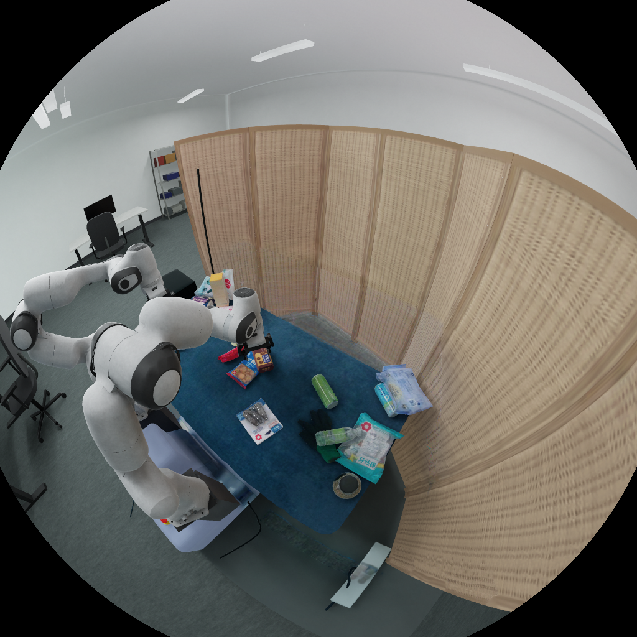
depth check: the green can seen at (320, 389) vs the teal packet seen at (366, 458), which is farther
green can
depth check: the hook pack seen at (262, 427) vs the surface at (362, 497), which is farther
surface at (362, 497)
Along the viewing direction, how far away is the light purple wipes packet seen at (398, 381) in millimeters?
928
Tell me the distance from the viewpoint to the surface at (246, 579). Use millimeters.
773
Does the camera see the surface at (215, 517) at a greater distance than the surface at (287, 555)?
no
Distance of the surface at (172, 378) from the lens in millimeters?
329
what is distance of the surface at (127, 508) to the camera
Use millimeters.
935
